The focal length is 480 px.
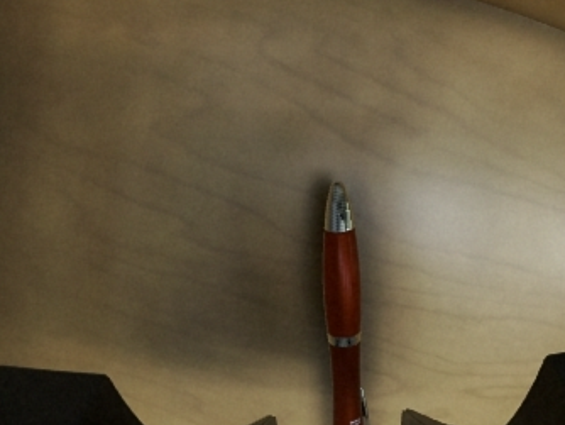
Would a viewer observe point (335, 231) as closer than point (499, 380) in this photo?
Yes

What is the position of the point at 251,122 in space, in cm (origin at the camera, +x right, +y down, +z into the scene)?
(-1.1, -3.0, 15.9)

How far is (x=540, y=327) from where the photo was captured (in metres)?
0.17

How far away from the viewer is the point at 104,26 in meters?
0.15

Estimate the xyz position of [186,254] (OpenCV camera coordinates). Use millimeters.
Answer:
(-35, 15, 173)

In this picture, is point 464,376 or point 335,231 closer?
point 335,231

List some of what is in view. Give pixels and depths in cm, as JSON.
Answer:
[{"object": "red pen", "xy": [342, 364], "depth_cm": 16.5}]

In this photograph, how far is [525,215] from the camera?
15.9 centimetres

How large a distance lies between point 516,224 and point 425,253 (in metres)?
0.04

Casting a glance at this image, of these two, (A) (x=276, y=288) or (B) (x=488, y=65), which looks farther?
(A) (x=276, y=288)

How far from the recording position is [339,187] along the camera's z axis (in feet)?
0.50

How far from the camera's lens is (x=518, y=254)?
0.16 meters

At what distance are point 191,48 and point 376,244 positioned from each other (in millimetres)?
93

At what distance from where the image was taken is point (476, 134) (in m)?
0.15

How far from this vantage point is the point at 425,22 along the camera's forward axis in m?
0.15

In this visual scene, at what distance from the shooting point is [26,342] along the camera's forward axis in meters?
0.19

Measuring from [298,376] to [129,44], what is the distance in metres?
0.14

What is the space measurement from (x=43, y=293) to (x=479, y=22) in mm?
196
